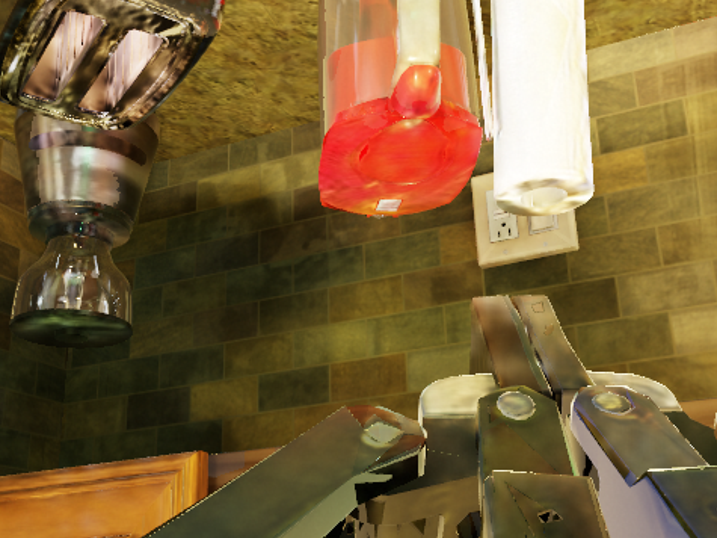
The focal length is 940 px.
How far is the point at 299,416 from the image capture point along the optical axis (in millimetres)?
1134

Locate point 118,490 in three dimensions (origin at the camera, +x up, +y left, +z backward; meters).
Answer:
(-0.168, 0.182, -0.719)

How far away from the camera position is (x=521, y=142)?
807 mm

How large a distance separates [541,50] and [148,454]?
2.351 feet

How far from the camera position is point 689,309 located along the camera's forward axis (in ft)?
3.197

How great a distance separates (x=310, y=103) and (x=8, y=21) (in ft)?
1.701

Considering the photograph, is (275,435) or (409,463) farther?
(275,435)

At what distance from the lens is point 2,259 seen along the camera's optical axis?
1242 mm

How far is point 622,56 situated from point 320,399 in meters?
0.540

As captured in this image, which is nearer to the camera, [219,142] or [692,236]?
[692,236]

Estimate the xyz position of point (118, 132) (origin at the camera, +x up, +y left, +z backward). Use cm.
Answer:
(16.8, 29.5, -116.8)

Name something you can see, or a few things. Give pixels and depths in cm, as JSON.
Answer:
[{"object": "white paper towel roll", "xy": [556, 56], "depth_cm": 83.2}]

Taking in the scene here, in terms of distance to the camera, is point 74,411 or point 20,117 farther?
point 74,411

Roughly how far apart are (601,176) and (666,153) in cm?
7.4

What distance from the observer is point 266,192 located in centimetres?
126.1

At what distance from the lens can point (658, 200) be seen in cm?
102.5

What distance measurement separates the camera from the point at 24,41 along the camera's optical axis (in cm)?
76.5

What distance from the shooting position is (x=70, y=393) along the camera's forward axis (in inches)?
51.14
